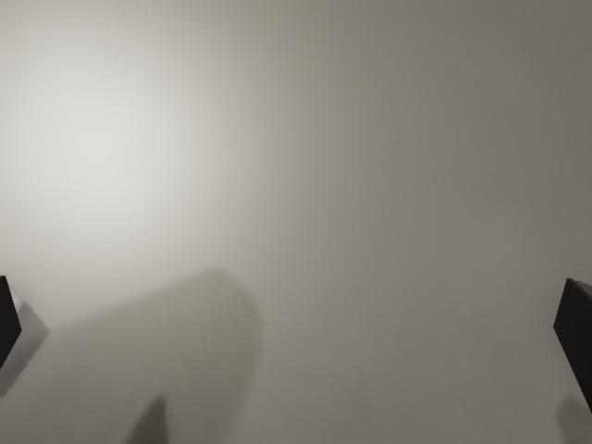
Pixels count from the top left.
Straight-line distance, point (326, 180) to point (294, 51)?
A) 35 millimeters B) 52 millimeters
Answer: A)
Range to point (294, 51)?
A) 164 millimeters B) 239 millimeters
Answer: A)
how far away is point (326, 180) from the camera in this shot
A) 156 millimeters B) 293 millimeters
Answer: A)
